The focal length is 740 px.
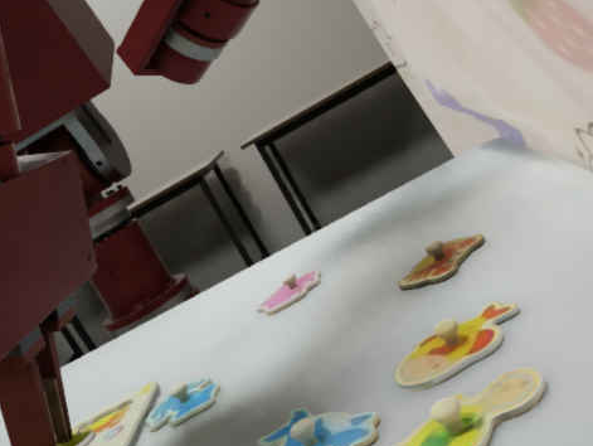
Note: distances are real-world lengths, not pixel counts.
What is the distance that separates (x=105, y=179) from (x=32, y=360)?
2.241ft

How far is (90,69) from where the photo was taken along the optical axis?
0.860m

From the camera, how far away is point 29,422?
15.02 inches

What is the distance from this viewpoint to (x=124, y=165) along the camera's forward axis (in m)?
1.003

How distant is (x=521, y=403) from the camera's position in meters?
0.287

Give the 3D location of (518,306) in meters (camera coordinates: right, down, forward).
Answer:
(0.109, 0.041, 0.369)

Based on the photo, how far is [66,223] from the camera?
406 millimetres

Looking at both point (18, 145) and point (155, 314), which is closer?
point (18, 145)

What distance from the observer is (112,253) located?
3.206 feet

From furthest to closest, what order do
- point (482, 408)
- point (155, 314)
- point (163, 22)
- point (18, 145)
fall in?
point (155, 314)
point (18, 145)
point (163, 22)
point (482, 408)

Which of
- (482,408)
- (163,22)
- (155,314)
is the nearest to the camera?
(482,408)

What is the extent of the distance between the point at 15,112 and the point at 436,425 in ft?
0.794

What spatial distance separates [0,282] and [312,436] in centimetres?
15.9

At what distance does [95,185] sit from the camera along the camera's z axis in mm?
974

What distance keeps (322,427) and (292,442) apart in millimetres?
16

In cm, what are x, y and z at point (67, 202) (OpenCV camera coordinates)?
(-12.8, -1.2, 41.0)

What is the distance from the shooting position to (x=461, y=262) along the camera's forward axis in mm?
474

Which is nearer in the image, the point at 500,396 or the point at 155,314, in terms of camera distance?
the point at 500,396

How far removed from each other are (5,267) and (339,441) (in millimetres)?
172

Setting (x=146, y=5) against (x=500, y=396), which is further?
(x=146, y=5)

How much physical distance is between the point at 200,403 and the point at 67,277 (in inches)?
5.04

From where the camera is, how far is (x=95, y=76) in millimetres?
864

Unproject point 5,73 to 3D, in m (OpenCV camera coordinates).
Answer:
(-0.138, -0.071, 0.350)
